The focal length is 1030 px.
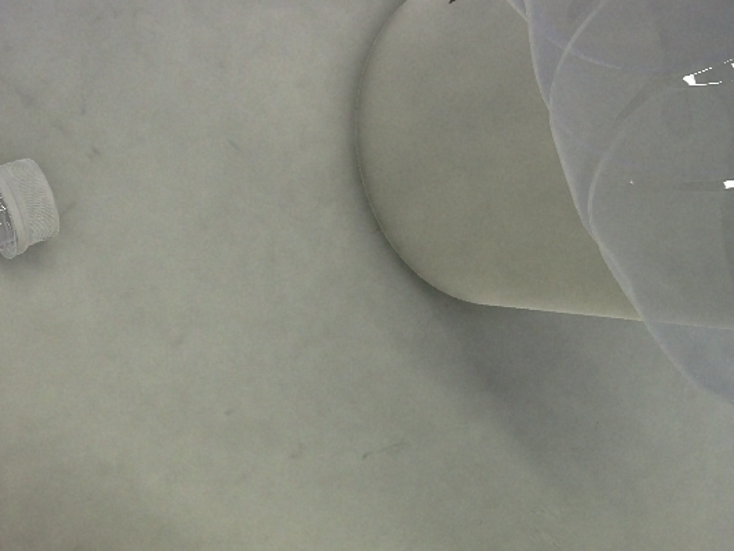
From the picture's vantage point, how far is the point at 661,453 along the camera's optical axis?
0.569 metres

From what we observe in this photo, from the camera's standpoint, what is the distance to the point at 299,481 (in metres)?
0.441

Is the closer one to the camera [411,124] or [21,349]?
[21,349]

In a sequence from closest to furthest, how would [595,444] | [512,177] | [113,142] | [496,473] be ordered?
[512,177], [113,142], [496,473], [595,444]

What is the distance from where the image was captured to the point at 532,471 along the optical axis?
1.692 ft

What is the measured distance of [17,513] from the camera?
0.376 meters

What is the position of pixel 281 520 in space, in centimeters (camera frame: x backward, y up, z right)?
(-43.6, -10.4, -3.6)

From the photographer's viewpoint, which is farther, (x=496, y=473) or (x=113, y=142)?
(x=496, y=473)

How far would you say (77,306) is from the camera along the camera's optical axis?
0.389m

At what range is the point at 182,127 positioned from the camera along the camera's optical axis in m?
0.415

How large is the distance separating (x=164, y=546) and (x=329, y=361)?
10.4 cm

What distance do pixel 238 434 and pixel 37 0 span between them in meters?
0.187

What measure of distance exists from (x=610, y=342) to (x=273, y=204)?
0.214 metres

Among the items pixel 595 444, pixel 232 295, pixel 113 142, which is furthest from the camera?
pixel 595 444

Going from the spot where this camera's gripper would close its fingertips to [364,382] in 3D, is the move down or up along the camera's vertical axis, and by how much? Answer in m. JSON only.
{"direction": "down", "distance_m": 0.029}

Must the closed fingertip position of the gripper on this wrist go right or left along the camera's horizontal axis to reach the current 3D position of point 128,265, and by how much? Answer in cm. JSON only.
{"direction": "left", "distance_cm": 9.3}

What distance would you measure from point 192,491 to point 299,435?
5.3 cm

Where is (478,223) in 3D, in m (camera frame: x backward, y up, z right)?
(-0.402, 0.020, 0.044)

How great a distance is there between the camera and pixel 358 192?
1.513ft

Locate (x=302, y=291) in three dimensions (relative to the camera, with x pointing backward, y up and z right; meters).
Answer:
(-0.444, -0.007, -0.028)

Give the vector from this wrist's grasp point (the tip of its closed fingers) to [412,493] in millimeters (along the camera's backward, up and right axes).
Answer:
(-370, -82, 21)

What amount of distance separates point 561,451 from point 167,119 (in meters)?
0.262

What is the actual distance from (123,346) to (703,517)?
0.360m

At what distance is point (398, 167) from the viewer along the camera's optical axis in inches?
16.98

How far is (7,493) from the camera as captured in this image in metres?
0.374

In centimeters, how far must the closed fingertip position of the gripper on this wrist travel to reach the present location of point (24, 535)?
31.0

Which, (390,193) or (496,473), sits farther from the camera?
(496,473)
